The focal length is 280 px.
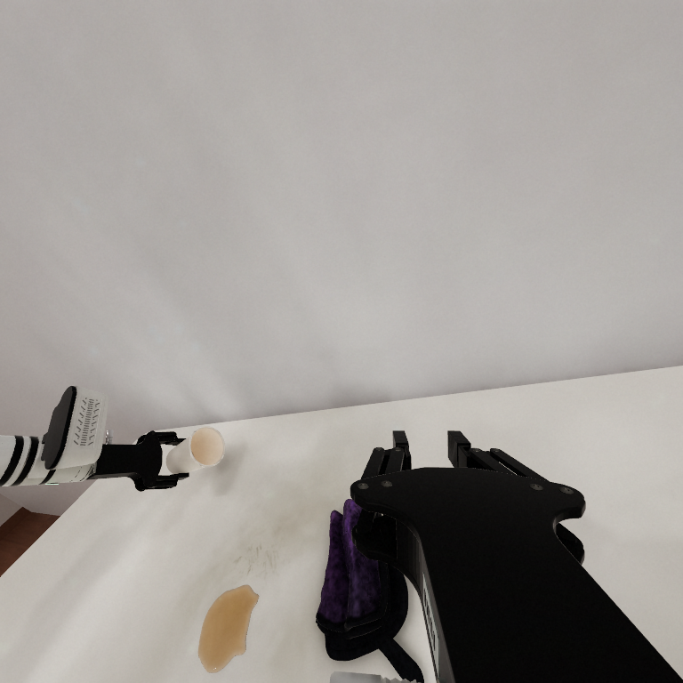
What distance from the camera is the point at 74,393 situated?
34.1cm

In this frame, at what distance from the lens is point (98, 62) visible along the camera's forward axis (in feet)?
1.084

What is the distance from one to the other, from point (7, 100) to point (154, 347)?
1.370ft

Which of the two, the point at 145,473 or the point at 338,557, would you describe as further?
the point at 145,473

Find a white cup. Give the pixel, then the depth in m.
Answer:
(209, 446), 0.533 m

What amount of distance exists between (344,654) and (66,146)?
70.3cm

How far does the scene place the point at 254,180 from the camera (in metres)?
0.361

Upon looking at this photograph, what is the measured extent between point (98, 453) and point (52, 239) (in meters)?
0.434

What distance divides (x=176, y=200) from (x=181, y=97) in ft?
0.406

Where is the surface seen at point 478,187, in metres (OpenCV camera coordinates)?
(0.150, -0.169, 0.305)

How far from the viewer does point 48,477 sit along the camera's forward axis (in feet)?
1.151

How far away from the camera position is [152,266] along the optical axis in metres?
0.485

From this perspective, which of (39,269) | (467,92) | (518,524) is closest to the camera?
(518,524)

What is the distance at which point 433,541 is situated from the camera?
0.087 m

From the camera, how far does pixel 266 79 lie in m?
0.299

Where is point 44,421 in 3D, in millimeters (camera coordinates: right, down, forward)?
(-1106, 297, 1038)

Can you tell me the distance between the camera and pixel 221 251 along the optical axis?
1.420 feet
